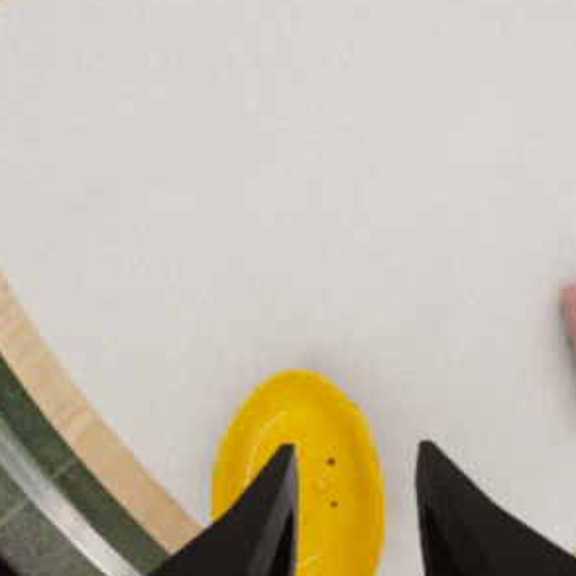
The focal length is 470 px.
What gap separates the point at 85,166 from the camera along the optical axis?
21.3 cm

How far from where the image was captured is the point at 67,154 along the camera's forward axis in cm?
21.2

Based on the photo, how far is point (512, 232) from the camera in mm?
219

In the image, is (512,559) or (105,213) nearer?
(512,559)

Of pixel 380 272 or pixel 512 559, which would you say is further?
pixel 380 272

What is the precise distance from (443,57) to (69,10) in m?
0.198

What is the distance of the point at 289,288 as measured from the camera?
0.724 ft

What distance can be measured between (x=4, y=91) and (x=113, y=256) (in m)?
0.115

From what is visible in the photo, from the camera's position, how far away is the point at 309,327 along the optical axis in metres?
0.223

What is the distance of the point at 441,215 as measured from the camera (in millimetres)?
218

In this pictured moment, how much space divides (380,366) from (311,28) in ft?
0.565

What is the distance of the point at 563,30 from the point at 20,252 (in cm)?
31.9

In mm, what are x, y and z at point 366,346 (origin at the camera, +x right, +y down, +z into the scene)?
(38, 29, 224)

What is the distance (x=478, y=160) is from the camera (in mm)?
215

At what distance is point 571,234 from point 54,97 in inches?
11.13

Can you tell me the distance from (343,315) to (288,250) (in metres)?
0.041

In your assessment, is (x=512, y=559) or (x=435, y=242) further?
(x=435, y=242)

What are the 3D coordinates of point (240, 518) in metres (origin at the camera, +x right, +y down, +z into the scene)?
(-0.008, 0.036, 0.068)

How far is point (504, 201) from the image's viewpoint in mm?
217

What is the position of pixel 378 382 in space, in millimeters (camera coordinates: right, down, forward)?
(45, 47, 226)

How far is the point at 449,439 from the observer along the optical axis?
0.756ft
